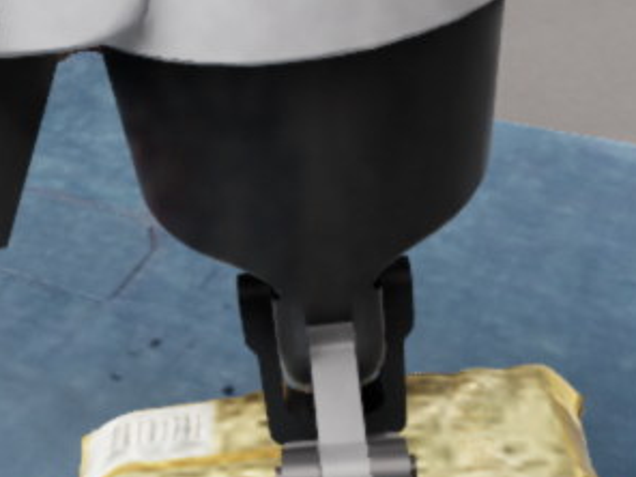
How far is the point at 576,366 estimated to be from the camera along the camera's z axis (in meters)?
0.451

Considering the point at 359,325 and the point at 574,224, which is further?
the point at 574,224

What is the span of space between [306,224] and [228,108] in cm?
2.6

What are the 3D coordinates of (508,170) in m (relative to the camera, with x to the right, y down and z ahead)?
(0.128, -0.044, 0.582)

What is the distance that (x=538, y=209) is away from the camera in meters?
0.550

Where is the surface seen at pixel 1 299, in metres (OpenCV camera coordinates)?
(-0.205, 0.039, 0.524)

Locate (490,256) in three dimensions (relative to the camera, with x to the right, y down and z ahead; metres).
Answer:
(0.105, 0.012, 0.520)

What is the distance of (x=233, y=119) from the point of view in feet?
0.444

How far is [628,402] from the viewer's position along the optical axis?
16.95 inches

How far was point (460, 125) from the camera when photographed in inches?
5.91

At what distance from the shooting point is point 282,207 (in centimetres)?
14.6

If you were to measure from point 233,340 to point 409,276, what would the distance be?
308 millimetres

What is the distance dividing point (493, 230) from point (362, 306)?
1.277ft

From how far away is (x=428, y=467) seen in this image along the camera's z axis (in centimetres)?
24.3

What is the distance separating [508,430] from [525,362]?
21.1 centimetres

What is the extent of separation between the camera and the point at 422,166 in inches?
5.82

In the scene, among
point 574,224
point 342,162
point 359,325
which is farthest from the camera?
point 574,224

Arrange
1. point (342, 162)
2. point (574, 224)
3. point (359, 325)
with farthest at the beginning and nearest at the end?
point (574, 224) > point (359, 325) > point (342, 162)

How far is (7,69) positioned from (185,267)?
38.9 centimetres

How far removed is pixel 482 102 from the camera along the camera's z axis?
0.154 m

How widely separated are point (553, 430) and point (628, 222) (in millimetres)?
314
